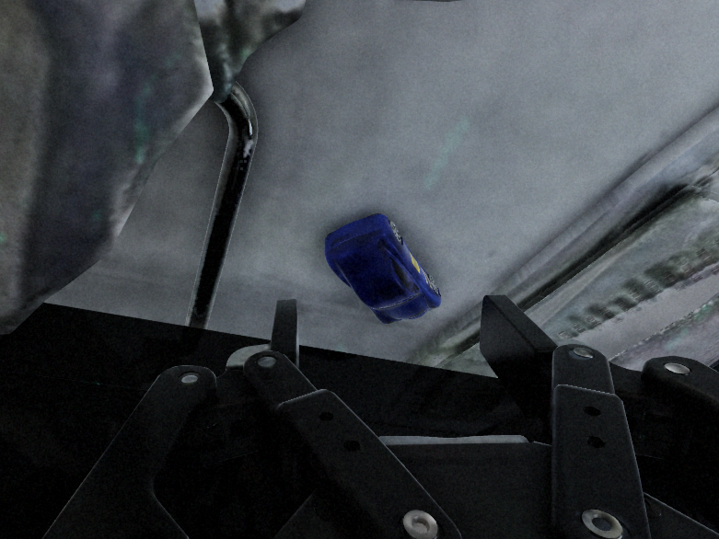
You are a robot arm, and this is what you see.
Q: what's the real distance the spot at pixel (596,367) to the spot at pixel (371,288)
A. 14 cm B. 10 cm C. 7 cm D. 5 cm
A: B
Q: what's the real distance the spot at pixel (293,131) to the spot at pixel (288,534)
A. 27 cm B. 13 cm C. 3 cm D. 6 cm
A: B
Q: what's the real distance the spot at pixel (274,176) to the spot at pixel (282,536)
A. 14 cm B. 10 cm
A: A
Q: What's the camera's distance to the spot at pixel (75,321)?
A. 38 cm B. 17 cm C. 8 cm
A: B
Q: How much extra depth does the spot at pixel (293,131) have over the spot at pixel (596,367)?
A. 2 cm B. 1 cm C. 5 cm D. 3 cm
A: C
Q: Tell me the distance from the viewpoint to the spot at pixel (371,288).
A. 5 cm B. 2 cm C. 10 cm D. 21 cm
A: D
